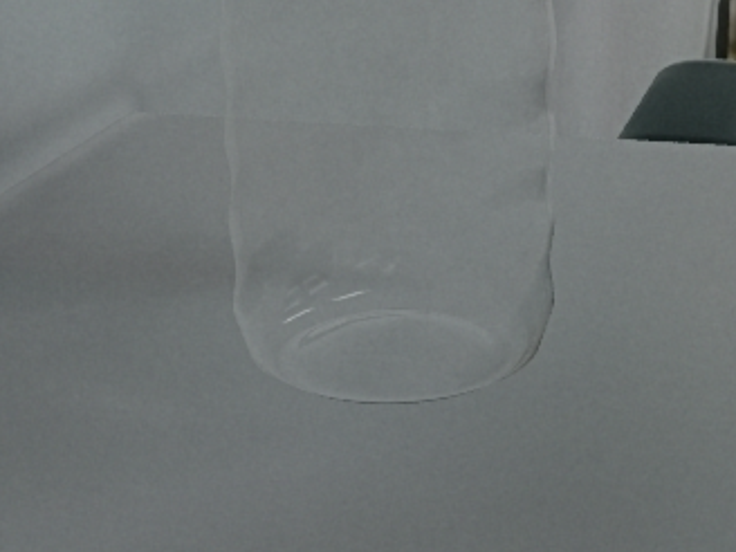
<question>Who is nearer to the camera, the spot at pixel (153, 218) or the spot at pixel (654, 416)?
A. the spot at pixel (153, 218)
B. the spot at pixel (654, 416)</question>
<answer>B</answer>
<question>Who is nearer to the camera, the spot at pixel (19, 288) or the clear water bottle at (436, 153)?
A. the clear water bottle at (436, 153)
B. the spot at pixel (19, 288)</question>
<answer>A</answer>
<question>Who is nearer to the camera, the spot at pixel (261, 497) or the spot at pixel (225, 357)?
A. the spot at pixel (225, 357)
B. the spot at pixel (261, 497)</question>
<answer>B</answer>
